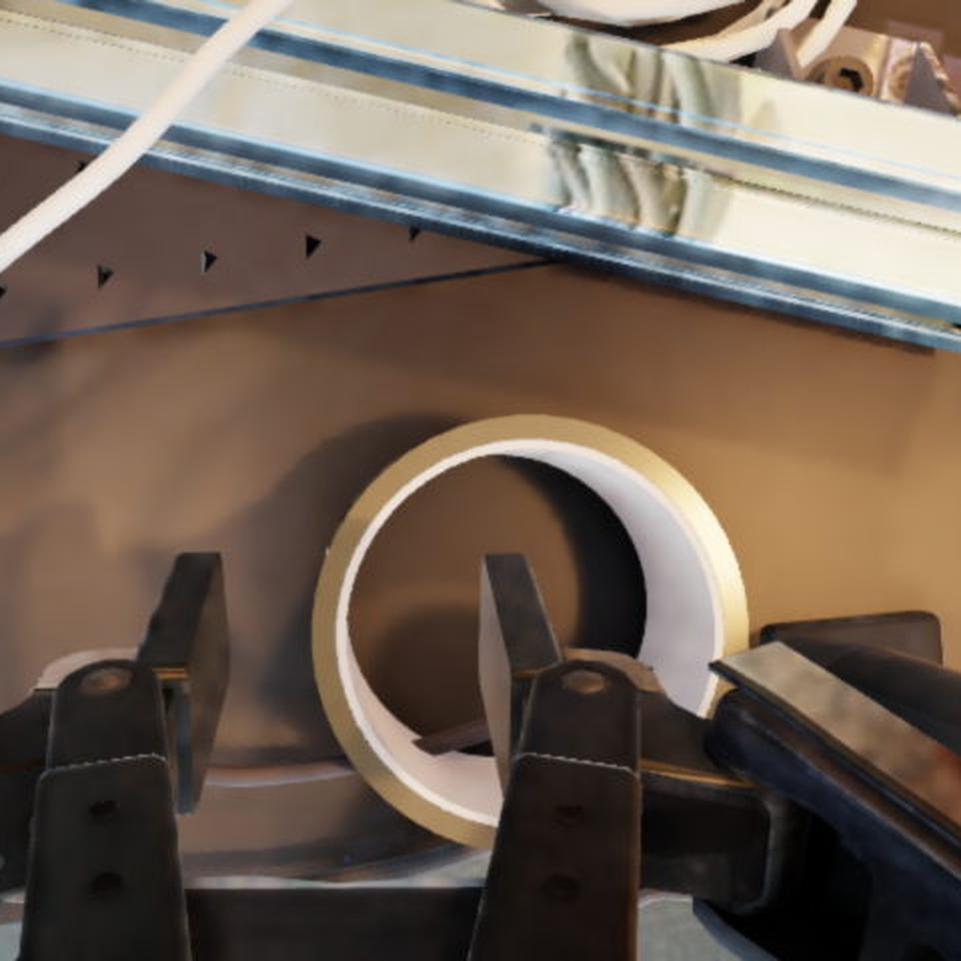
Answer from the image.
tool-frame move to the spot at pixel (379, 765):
4 millimeters right; 52 millimeters down; 31 millimeters forward.
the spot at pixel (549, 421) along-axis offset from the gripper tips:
55 millimeters.
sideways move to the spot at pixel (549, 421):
39 millimeters right.
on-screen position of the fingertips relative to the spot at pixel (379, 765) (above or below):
Above.
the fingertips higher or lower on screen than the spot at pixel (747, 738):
Higher.
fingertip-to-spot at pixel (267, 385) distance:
106 millimeters.
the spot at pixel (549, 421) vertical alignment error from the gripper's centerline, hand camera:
14 millimeters up.
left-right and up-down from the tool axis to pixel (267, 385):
24 millimeters left; 10 millimeters up.
